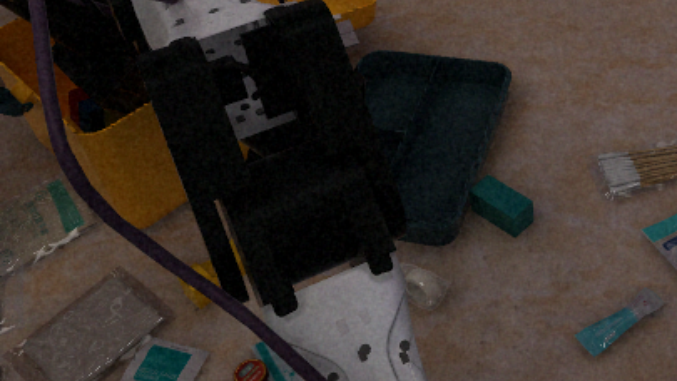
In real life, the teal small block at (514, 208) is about two inches long.
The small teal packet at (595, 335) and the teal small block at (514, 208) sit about five inches from each other.
